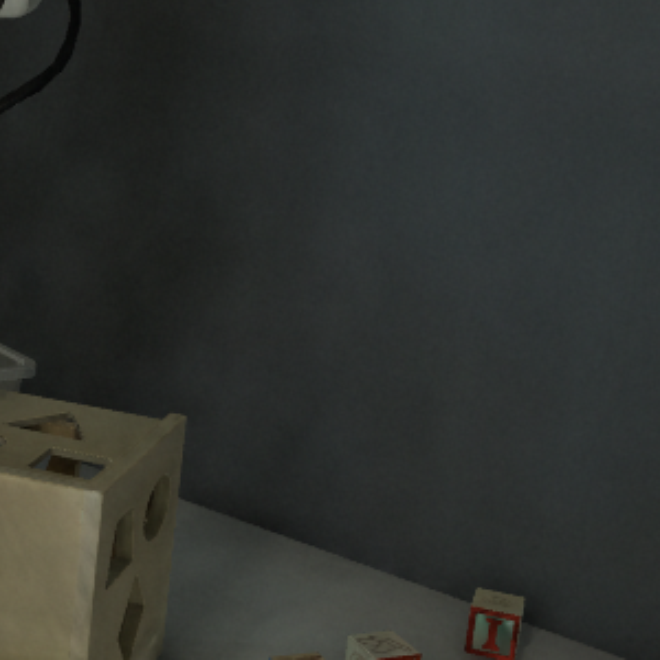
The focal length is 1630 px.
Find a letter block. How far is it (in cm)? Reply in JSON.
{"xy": [489, 610], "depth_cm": 96.0}
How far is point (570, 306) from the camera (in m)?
0.981
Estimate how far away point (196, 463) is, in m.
1.167
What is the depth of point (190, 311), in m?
1.157
